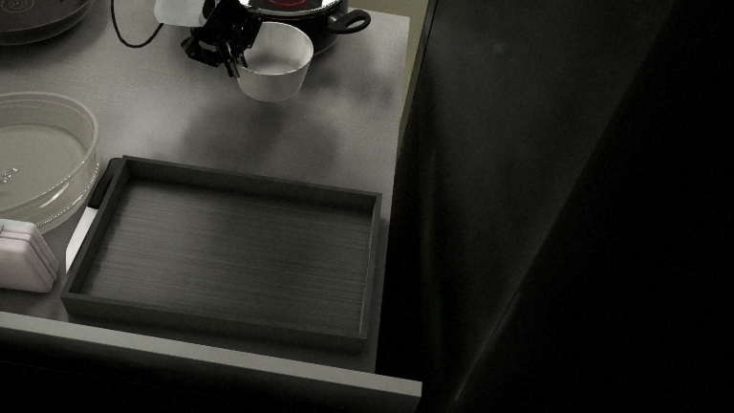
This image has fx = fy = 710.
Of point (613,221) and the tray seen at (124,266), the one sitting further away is the tray seen at (124,266).
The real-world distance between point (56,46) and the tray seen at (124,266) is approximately 491 mm.
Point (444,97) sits 1078 mm from the camera.
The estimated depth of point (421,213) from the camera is 1186 mm.
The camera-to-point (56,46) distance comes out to 1207 mm.
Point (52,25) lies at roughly 1165 mm from the camera.
